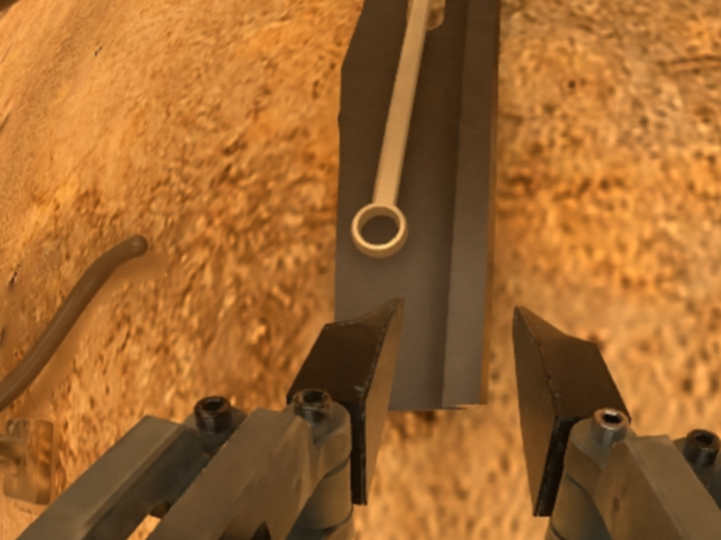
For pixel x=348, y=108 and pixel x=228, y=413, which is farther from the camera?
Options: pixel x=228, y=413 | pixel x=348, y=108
pixel x=348, y=108
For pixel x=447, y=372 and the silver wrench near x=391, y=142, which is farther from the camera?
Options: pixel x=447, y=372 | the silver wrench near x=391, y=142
the silver wrench near x=391, y=142
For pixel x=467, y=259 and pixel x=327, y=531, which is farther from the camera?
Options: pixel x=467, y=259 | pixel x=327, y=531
pixel x=467, y=259
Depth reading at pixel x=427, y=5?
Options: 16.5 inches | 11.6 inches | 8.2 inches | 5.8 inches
8.2 inches
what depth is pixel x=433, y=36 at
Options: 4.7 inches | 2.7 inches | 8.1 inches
8.1 inches
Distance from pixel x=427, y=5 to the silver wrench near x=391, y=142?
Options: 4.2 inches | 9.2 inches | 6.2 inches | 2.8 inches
2.8 inches
